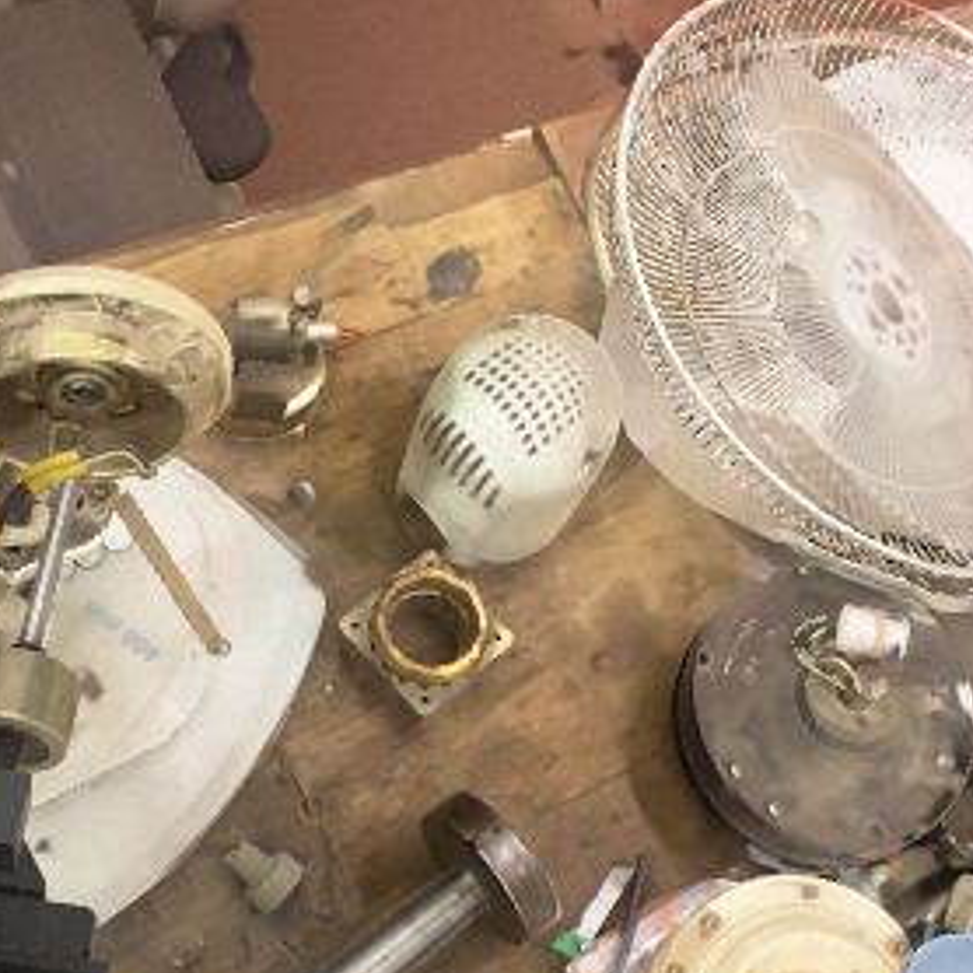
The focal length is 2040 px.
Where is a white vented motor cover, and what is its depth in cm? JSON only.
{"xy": [470, 470], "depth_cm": 108.3}
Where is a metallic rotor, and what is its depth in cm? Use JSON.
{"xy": [5, 719], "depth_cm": 70.1}
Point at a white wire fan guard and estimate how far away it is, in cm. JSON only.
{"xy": [831, 327], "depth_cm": 127.6}
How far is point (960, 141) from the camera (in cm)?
138.2
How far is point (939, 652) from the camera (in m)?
1.197
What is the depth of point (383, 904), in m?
1.105
